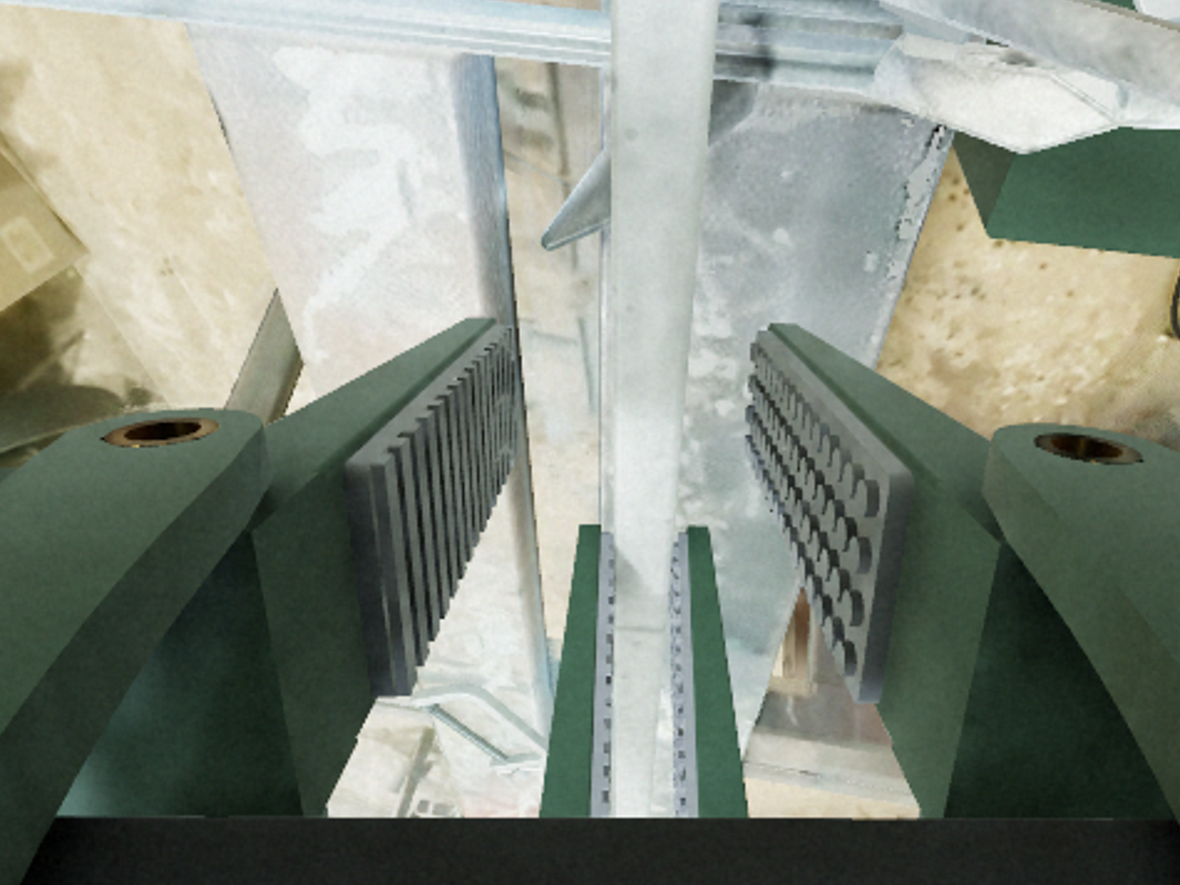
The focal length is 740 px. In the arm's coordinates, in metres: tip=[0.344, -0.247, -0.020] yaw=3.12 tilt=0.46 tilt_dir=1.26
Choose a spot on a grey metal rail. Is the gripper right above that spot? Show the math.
Grey metal rail: at (381, 6)
Going straight down, the gripper lands at: (637, 371)
Offset right in the picture: about -0.083 m
Offset up in the picture: about 0.023 m
Picture right, in the arm's axes = (cos(yaw), sin(yaw)) = (cos(3.12), sin(3.12)) = (-1.000, 0.022)
Picture up, in the arm's axes = (-sin(yaw), cos(yaw)) = (-0.022, -1.000)
Move = offset right * picture right + offset up * picture up = -0.083 * (-1.000, 0.022) + 0.023 * (-0.022, -1.000) = (0.082, -0.025) m
New position = tip + move = (0.344, -0.247) + (0.082, -0.025) = (0.426, -0.272) m
Length of the move = sqrt(0.082^2 + (-0.025)^2) = 0.086 m
Lined up (within 0.02 m)? 0.086 >= 0.02, so no
